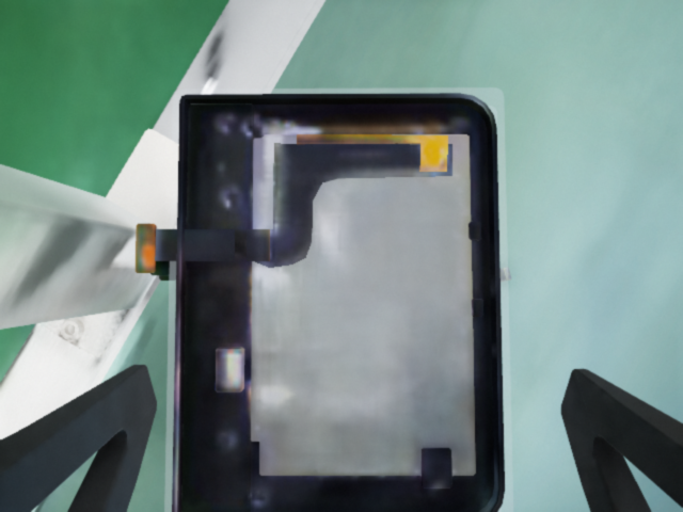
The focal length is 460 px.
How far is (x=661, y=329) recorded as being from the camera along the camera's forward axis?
26.1cm

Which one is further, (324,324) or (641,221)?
(641,221)

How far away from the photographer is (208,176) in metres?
0.134

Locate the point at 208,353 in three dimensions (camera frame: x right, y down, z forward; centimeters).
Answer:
(-3.8, 2.8, 13.1)

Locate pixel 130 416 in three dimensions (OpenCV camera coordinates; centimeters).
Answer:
(-4.6, 3.5, 10.2)

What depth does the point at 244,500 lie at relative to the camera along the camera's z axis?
0.129 m

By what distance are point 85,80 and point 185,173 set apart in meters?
0.197

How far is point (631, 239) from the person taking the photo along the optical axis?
0.264 meters

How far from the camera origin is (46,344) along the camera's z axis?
0.263m

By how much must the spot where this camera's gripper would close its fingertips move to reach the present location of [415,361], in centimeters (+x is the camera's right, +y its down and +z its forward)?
(1.7, -0.2, 2.0)

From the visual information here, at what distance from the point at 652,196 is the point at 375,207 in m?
0.214

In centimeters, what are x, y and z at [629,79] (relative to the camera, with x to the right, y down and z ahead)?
(16.7, -10.2, 26.9)

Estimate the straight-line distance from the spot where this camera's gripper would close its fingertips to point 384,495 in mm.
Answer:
41

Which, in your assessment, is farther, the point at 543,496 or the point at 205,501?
the point at 543,496

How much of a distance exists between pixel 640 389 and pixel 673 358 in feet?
0.084

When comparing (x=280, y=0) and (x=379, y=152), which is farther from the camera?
(x=280, y=0)

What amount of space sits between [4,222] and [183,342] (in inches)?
2.53

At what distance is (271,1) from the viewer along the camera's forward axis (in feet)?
0.895

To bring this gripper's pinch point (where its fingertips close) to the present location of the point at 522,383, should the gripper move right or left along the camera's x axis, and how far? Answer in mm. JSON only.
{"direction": "right", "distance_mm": 98}

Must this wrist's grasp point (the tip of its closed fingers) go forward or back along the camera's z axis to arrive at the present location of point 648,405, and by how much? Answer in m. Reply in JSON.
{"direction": "back", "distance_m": 0.024}

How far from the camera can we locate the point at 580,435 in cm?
10.4

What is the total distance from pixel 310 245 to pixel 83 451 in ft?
0.238

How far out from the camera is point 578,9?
27.2cm

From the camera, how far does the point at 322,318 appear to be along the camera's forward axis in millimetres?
132

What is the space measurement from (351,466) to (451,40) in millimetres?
241
